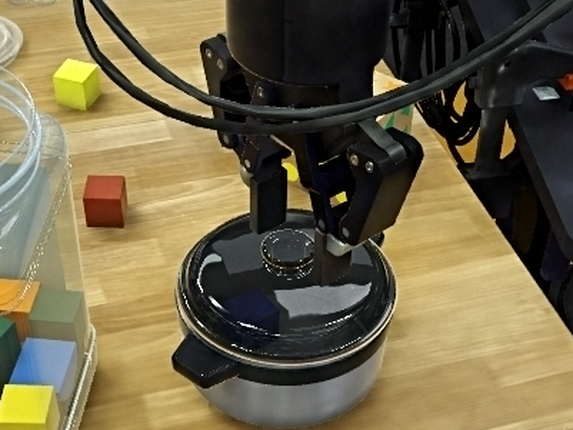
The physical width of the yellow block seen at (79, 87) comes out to 3.7 cm.
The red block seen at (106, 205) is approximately 3.0 cm in width.
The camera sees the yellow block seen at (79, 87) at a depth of 77.5 cm.
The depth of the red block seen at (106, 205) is 68.1 cm.
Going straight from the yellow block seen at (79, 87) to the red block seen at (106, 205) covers 14.4 cm.
